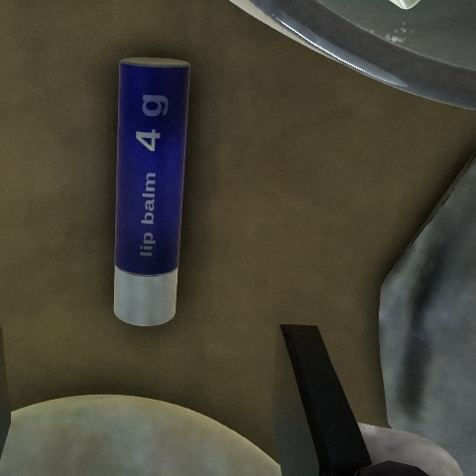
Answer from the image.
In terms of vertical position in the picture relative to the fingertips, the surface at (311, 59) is further up.
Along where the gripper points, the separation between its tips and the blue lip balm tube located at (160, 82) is 2 inches.
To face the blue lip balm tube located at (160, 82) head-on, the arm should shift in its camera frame up.
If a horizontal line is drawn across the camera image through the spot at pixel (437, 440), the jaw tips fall above it.
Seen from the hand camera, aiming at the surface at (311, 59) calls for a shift up.
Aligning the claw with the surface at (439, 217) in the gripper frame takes 3 inches to the right and 0 inches up.
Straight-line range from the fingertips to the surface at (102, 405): 2 inches.
